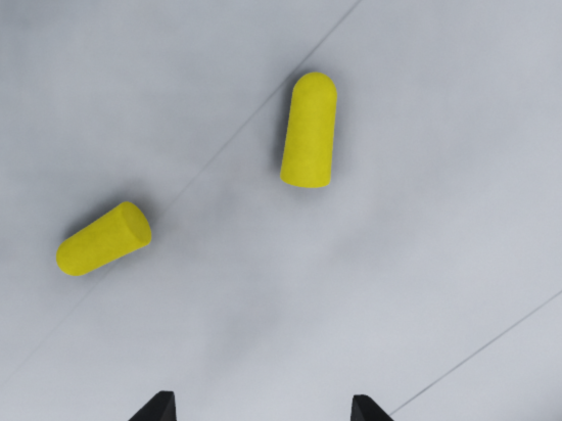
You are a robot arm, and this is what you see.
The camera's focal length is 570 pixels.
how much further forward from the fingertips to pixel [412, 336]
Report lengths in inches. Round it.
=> 2in.
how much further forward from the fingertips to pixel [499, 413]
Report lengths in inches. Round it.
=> 2in.
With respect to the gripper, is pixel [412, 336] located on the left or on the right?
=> Right, judging by the image.
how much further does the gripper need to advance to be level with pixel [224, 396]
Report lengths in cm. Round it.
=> Estimated 4cm.
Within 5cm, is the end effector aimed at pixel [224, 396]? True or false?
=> True
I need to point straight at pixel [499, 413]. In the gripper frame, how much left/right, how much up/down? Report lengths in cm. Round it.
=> It's 7cm right and 4cm down in the gripper's frame.
